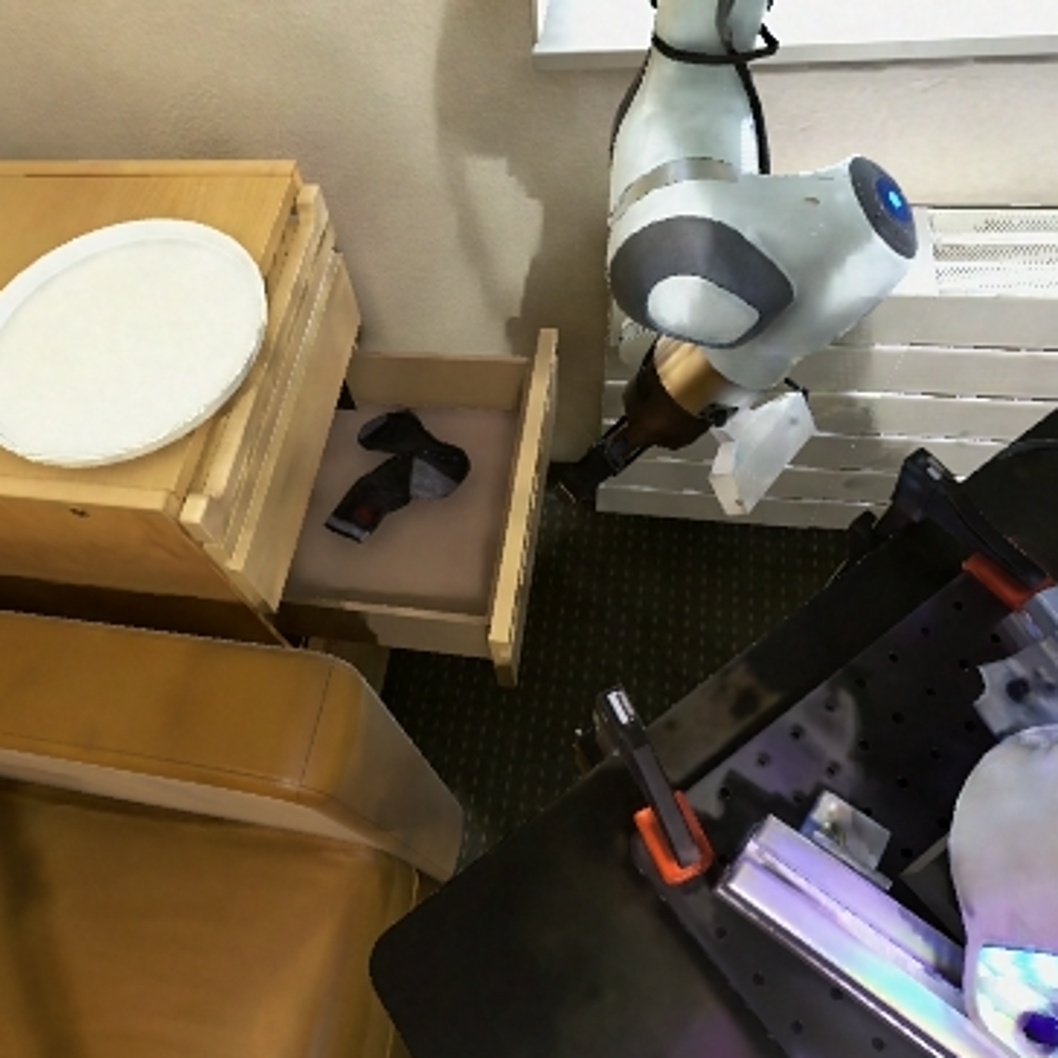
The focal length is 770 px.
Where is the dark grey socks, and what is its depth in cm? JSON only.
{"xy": [446, 469], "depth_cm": 90.8}
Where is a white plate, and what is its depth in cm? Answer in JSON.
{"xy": [59, 356], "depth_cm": 65.3}
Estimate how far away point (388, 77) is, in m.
0.751
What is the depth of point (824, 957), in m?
0.347
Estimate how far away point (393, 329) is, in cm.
106.7
